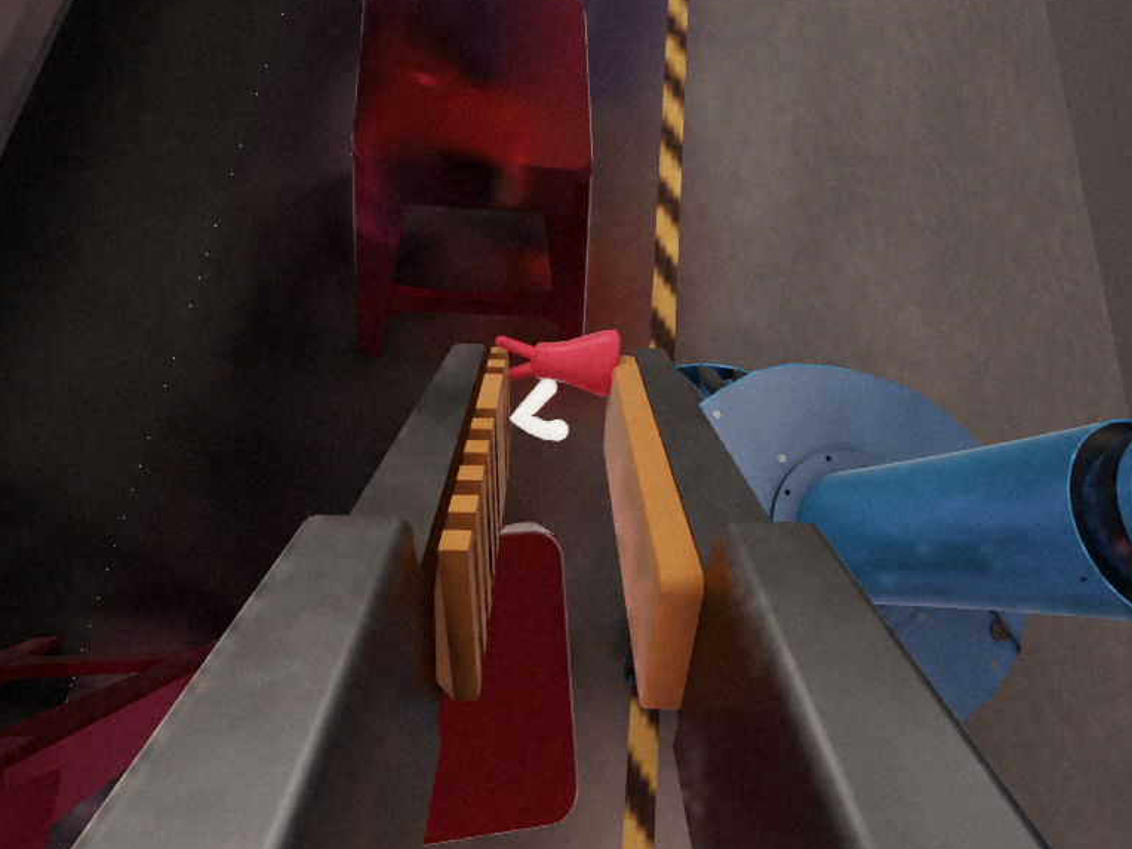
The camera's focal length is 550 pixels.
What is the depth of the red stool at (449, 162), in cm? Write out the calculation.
Real size: about 27.7 cm
Opposite edges: (352, 162), (592, 162)
Size in pixels = 592 - 352 = 240 px
Depth = focal length * real size / size in pixels = 550 * 27.7 / 240 = 63.5 cm
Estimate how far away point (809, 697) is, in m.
0.024
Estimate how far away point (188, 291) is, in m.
1.002
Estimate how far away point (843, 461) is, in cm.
81.4
